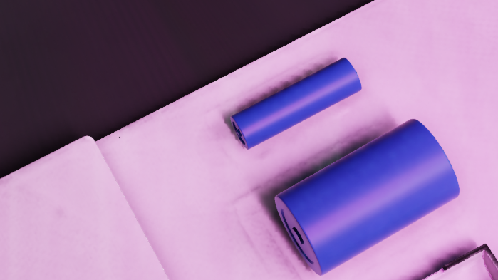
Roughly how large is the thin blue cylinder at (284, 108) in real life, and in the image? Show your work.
Actual size ≈ 5.1 cm
Edges: (236, 134), (356, 72)
Apparent size = √((356 - 236)² + (134 - 72)²) = 135 px
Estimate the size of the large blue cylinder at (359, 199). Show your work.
Actual size ≈ 6.2 cm
Edges: (291, 240), (443, 151)
Apparent size = √((443 - 291)² + (240 - 151)²) = 176 px
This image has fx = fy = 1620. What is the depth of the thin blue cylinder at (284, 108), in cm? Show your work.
Distance from the camera = focal length × actual size / apparent size = 1620 × 5.1 / 135 = 61.2 cm
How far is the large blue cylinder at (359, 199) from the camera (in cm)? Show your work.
Distance from the camera = focal length × actual size / apparent size = 1620 × 6.2 / 176 = 57.1 cm
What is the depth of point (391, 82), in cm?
62.0
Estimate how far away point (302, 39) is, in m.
0.63
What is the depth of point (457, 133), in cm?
60.6
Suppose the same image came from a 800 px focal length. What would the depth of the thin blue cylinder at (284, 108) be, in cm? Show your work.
Distance from the camera = focal length × actual size / apparent size = 800 × 5.1 / 135 = 30.2 cm
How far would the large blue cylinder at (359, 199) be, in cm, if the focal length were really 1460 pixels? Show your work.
Distance from the camera = focal length × actual size / apparent size = 1460 × 6.2 / 176 = 51.4 cm
